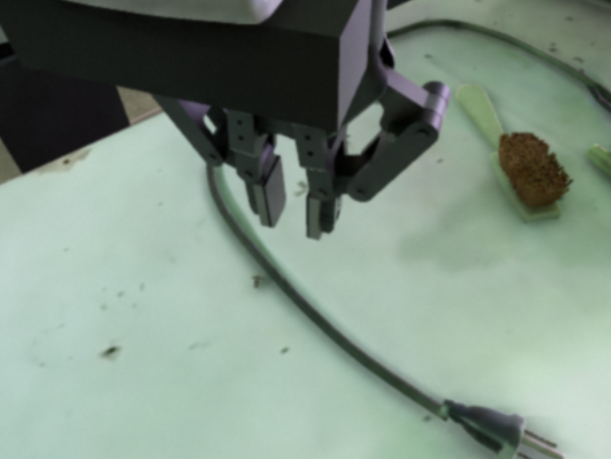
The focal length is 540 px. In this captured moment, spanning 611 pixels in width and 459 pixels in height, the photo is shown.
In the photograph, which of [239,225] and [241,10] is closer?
[241,10]

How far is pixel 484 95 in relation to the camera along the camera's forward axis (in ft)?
1.510

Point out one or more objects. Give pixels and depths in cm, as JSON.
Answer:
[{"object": "black power cord", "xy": [488, 434], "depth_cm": 27.7}, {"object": "brush", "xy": [512, 162], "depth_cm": 38.5}]

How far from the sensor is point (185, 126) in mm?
247

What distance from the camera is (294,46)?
110 mm

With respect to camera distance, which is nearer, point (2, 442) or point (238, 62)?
point (238, 62)

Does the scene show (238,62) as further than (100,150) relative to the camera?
No

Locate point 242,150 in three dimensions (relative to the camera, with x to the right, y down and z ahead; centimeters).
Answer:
(-2.8, -3.5, 23.9)

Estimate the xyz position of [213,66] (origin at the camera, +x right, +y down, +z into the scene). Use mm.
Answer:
(-21, -37, 122)

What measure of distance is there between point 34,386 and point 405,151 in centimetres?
25.9

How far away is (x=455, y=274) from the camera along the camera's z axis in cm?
35.9

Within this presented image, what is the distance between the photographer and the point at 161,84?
0.132m

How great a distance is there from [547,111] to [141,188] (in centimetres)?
33.8

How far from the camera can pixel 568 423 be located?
29.8cm

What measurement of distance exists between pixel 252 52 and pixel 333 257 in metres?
0.264

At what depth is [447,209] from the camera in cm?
39.5

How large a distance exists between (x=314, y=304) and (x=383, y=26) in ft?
0.653

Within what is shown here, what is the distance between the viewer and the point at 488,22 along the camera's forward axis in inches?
21.39
